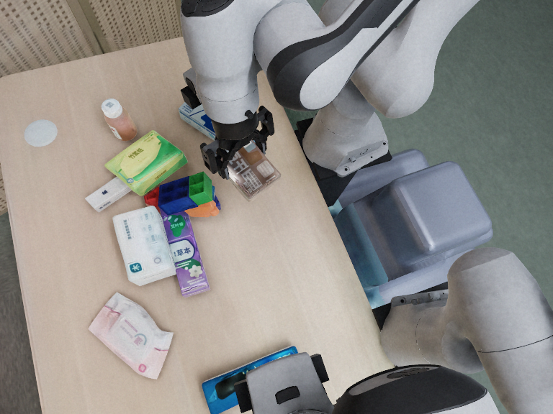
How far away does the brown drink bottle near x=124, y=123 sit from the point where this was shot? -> Along the camera's viewing axis, the brown drink bottle near x=124, y=123 is 859 mm out.
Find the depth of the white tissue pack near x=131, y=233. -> The estimated depth of the white tissue pack near x=131, y=233 from the camera is 774 mm.
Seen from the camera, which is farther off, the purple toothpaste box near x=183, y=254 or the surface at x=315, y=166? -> Given the purple toothpaste box near x=183, y=254 and the surface at x=315, y=166, the farther one from the lens is the surface at x=315, y=166.
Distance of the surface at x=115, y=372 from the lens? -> The distance between the lens and the surface at x=115, y=372 is 758 mm.
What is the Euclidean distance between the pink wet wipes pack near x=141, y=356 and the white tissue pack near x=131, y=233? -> Straight-line distance, the pink wet wipes pack near x=141, y=356 to the white tissue pack near x=131, y=233: 246 mm.
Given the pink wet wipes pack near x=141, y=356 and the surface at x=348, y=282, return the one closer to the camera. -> From the camera's viewpoint, the closer of the pink wet wipes pack near x=141, y=356 and the surface at x=348, y=282 is the pink wet wipes pack near x=141, y=356.
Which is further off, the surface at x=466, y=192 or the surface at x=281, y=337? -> Of the surface at x=466, y=192 and the surface at x=281, y=337, the more distant from the viewpoint is the surface at x=466, y=192.
